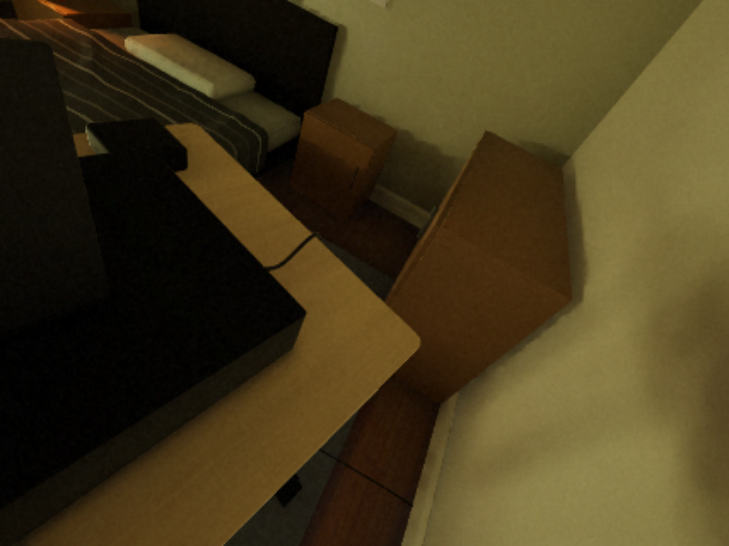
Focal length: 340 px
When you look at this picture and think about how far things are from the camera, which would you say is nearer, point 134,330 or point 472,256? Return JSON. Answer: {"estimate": "point 134,330"}
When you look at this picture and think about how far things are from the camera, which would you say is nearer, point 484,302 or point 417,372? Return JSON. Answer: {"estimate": "point 484,302"}
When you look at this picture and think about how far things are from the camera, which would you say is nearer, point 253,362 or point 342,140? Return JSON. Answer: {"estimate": "point 253,362"}
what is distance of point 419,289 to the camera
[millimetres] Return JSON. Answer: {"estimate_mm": 1185}
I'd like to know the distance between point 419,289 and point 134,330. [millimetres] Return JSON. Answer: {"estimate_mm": 964}
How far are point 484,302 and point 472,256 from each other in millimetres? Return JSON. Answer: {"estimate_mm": 178}
